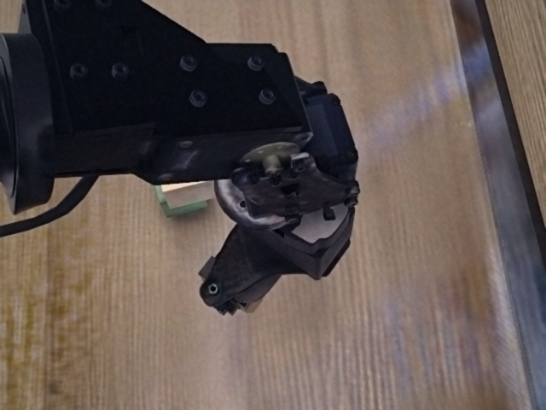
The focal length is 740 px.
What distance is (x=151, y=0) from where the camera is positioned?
55.5 cm

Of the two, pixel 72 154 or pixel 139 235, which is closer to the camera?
pixel 72 154

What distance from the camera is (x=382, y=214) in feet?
1.618

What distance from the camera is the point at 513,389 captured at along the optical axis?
0.453 metres

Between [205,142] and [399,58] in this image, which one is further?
[399,58]

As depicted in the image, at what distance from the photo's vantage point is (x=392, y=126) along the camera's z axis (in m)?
0.515

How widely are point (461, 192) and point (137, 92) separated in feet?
1.088

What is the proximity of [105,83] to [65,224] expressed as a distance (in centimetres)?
30.6

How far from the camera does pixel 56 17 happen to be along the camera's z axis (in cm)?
21.1

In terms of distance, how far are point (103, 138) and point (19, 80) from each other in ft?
0.103

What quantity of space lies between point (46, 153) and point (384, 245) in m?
0.325

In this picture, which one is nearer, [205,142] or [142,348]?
[205,142]

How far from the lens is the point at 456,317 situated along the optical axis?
46.8cm

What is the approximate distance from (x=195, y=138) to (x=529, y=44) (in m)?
0.236

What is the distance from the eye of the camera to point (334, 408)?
0.451 m

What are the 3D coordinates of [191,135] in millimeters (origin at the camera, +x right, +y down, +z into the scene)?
(-23, -20, 212)

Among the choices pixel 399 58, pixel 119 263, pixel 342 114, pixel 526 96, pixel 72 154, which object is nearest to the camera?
pixel 72 154

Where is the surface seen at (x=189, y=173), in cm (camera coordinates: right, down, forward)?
(-2.7, -1.0, 23.8)

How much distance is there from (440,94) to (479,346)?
0.178 m

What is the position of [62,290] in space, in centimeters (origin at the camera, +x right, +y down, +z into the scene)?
(-13.7, 5.6, 48.0)

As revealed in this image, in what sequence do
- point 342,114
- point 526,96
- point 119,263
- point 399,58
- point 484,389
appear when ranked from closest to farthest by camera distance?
point 342,114 → point 526,96 → point 484,389 → point 119,263 → point 399,58

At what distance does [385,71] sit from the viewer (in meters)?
0.530

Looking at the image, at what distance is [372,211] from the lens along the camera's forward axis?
494 mm
